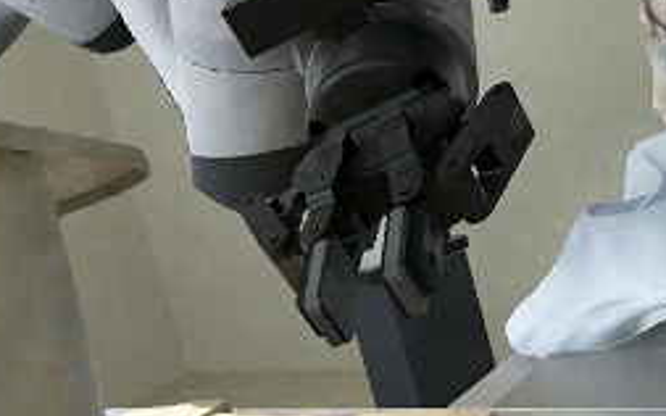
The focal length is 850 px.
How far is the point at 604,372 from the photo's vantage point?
59.3 centimetres

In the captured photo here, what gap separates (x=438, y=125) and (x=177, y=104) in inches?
12.81

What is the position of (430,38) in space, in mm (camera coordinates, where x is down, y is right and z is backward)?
(-80, 46, -398)

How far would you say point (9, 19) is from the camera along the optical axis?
88.2cm

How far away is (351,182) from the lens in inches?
13.44

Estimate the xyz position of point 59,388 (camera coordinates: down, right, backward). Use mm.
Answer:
(37, -55, -182)

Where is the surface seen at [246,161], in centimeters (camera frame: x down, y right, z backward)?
(-2.8, -5.1, -51.7)

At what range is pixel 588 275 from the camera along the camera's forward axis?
666 mm

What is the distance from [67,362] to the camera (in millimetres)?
188

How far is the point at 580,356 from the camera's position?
637 mm

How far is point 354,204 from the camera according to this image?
345 millimetres

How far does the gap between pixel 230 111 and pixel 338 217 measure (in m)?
0.194

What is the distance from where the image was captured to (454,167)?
30.2 cm

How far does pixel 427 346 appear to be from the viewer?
1.193 m
